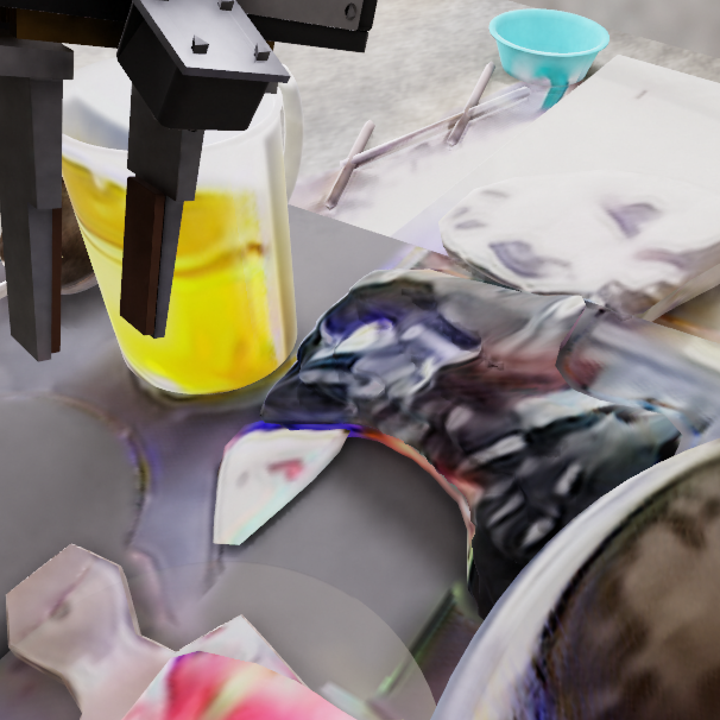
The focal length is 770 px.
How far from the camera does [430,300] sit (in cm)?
49.2

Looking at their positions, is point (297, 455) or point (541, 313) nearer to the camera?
point (297, 455)

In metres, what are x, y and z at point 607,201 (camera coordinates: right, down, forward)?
(0.200, -0.127, 0.617)

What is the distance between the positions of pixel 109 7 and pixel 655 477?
20.8 cm

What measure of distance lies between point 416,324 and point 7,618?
0.845 feet

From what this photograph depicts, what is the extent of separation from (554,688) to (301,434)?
0.774 ft

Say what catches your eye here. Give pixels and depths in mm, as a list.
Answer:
- crumpled dark plastic bag [402,339]: 450 mm
- small white packaging [288,466]: 418 mm

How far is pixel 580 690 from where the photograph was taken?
0.766ft

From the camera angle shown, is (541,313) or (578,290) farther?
(578,290)

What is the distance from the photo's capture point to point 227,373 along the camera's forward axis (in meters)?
0.46

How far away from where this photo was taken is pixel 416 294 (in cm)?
49.1

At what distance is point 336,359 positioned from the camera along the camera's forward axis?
43.3 cm

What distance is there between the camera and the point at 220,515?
0.40 meters

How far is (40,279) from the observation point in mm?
219

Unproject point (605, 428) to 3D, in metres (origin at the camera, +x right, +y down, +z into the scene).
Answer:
(0.121, 0.034, 0.370)

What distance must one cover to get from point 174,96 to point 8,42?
3.8cm

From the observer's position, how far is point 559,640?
23.0 cm

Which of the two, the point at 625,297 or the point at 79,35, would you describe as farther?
the point at 625,297
